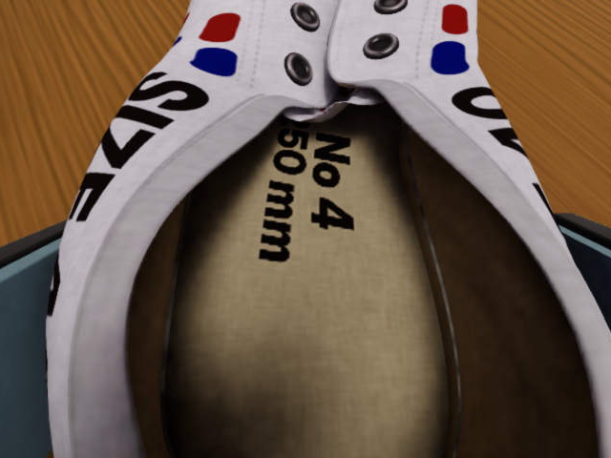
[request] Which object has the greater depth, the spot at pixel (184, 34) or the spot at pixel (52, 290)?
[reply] spot at pixel (184, 34)
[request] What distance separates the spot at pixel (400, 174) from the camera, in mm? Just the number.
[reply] 93
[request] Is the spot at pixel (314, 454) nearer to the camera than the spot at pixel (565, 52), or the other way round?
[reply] spot at pixel (314, 454)
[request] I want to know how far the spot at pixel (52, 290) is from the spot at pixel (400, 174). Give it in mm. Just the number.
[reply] 78
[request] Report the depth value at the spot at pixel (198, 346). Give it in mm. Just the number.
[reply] 75
